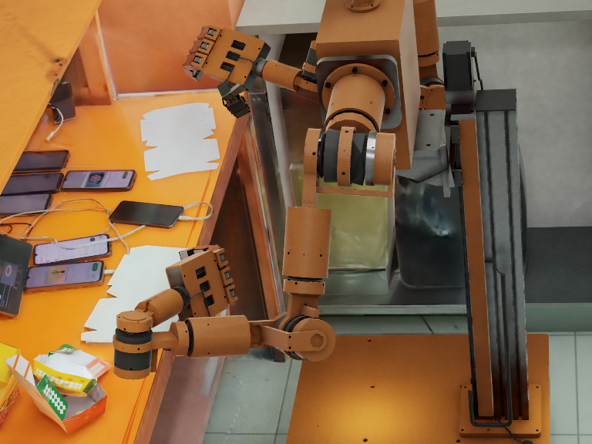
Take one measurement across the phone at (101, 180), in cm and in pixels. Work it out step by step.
True span ≈ 17.1 cm
Edge pixels: (63, 181), (133, 180)
Apparent span = √((133 - 63)² + (181 - 180)²) = 70 px
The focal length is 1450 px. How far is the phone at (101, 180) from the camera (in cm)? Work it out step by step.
Distance = focal length × true span / apparent span = 1450 × 17.1 / 70 = 354.2 cm
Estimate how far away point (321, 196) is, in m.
4.096
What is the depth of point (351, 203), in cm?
409.3
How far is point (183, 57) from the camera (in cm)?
368.8
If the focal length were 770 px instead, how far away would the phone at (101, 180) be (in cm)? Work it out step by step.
Distance = focal length × true span / apparent span = 770 × 17.1 / 70 = 188.1 cm
